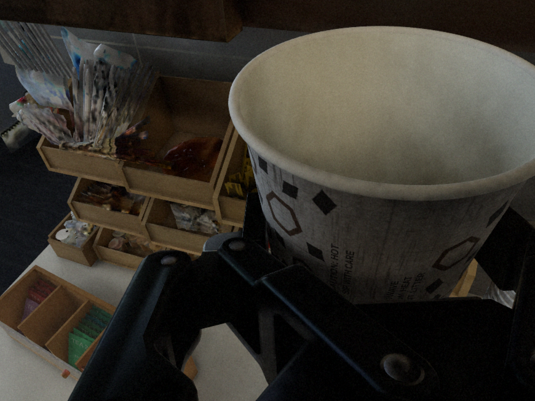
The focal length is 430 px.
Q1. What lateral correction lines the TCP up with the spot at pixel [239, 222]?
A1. Relative to the jaws, the side-to-side position of the spot at pixel [239, 222] is 7.1cm left.

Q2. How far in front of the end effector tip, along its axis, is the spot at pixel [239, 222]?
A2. Measured along the approach axis, the fingertips are short of the spot at pixel [239, 222] by 38.1cm.

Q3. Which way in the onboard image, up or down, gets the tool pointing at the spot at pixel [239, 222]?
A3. In the camera picture, the vertical way to aim at the spot at pixel [239, 222] is down.

